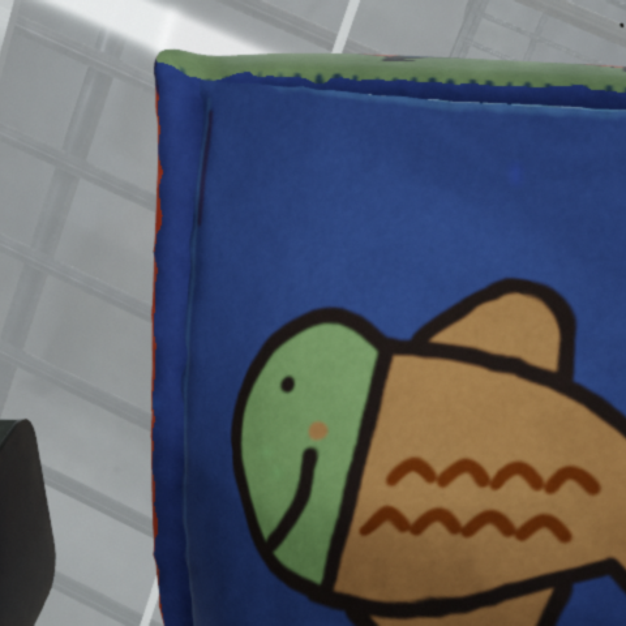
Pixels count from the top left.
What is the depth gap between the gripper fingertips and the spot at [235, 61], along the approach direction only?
Approximately 5mm.
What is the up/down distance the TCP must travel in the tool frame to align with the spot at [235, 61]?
The spot at [235, 61] is 43mm up.
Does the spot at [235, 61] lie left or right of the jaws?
Looks like left.
